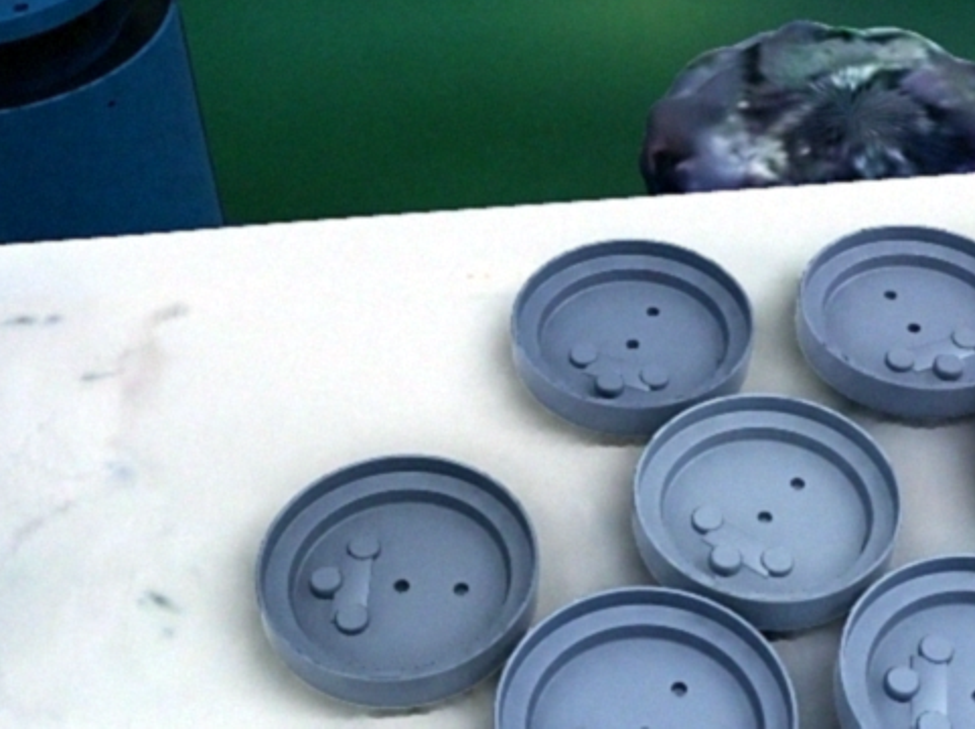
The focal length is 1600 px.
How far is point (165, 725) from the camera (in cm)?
34.8
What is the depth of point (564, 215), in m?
0.471
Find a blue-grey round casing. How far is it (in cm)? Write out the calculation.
Position in the image: (337, 576)
Edges: (255, 581), (540, 581)
Size in the image = 540 − 255 = 285 px
Physical size ≈ 6.5 cm
Depth = focal length × physical size / size in the image = 1600 × 6.5 / 285 = 36.5 cm
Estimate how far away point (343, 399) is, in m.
0.417
